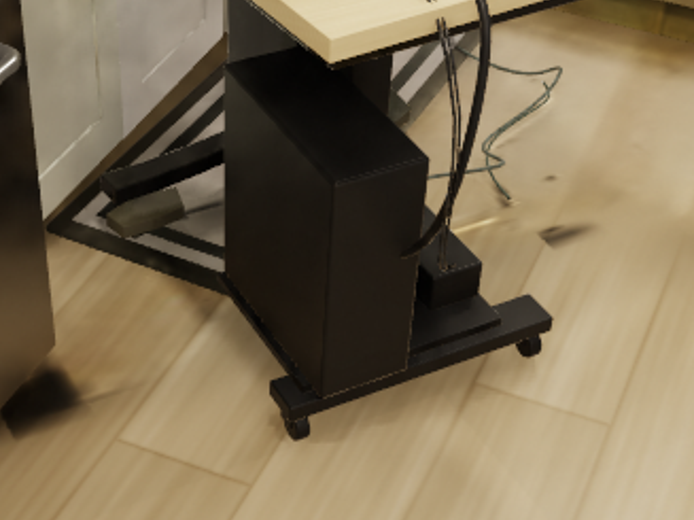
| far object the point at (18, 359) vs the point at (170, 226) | The point at (170, 226) |
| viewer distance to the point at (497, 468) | 2.18 meters |
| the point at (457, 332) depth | 2.26 meters |
